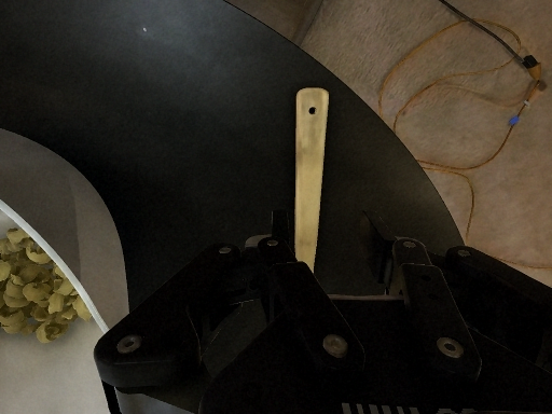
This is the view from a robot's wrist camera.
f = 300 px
distance from camera to pixel column 378, row 196? Reply in plain English. -> 0.287 m.
Estimate depth: pixel column 512, row 174. Reply in plain English. -> Pixel column 512, row 174 sits about 1.100 m away.
Give an estimate of the distance between pixel column 194, row 321 and pixel column 378, row 196. Reply in plain English. -> Estimated: 0.230 m.
